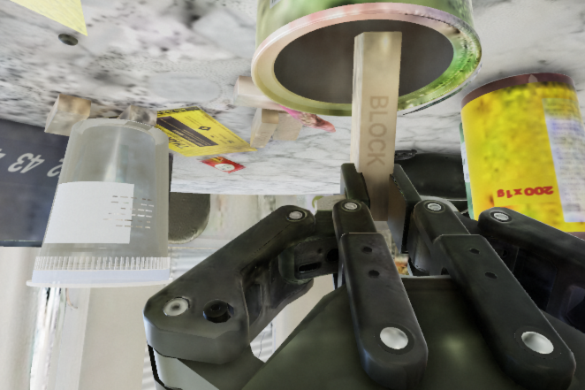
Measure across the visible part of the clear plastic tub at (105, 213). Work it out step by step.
Actual size ≈ 13.9 cm
Edges: (96, 118), (99, 287)
Apparent size = √((99 − 96)² + (287 − 118)²) = 169 px
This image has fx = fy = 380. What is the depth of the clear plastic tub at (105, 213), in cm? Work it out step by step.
Depth = focal length × actual size / apparent size = 380 × 13.9 / 169 = 31.3 cm
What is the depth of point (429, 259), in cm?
12.4
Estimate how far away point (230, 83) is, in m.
0.298
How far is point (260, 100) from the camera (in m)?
0.292
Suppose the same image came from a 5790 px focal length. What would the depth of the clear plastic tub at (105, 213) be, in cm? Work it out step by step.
Depth = focal length × actual size / apparent size = 5790 × 13.9 / 169 = 476.2 cm
